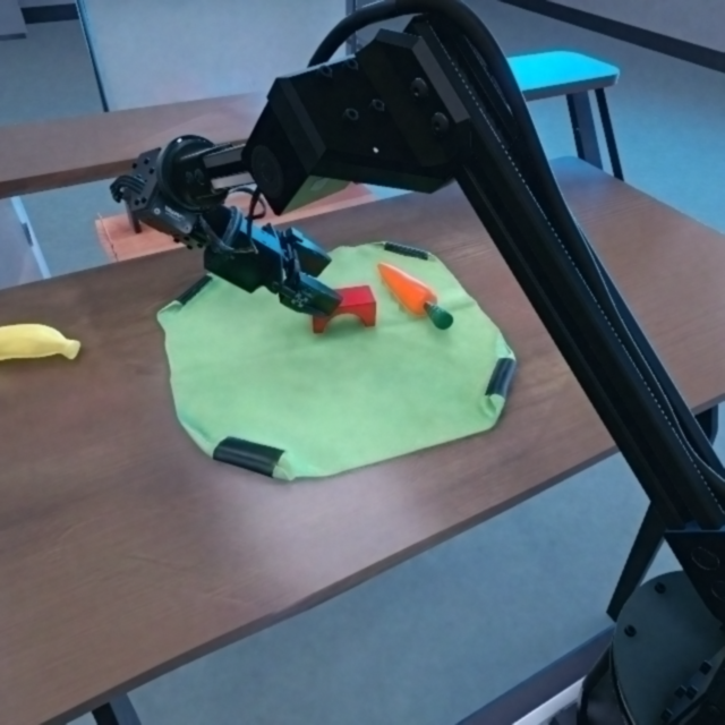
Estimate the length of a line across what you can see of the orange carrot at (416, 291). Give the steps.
Actual size ≈ 2.9 cm
Edges: (403, 305), (424, 284)
Size in the image = sqrt((424 - 403)^2 + (305 - 284)^2) = 30 px
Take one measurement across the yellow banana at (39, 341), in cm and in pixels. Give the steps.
Actual size ≈ 2.7 cm
Edges: (39, 325), (40, 356)
Size in the image = sqrt((40 - 39)^2 + (356 - 325)^2) = 31 px
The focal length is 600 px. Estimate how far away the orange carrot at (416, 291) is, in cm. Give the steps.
Distance = focal length * actual size / size in the image = 600 * 2.9 / 30 = 58.0 cm
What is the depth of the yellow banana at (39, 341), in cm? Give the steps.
Distance = focal length * actual size / size in the image = 600 * 2.7 / 31 = 52.3 cm
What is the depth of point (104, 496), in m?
0.420
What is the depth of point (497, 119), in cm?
20.6
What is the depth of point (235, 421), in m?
0.471
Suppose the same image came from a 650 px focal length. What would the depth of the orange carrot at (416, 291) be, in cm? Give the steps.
Distance = focal length * actual size / size in the image = 650 * 2.9 / 30 = 62.8 cm
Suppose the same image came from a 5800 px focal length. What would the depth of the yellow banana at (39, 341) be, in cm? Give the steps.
Distance = focal length * actual size / size in the image = 5800 * 2.7 / 31 = 505.2 cm
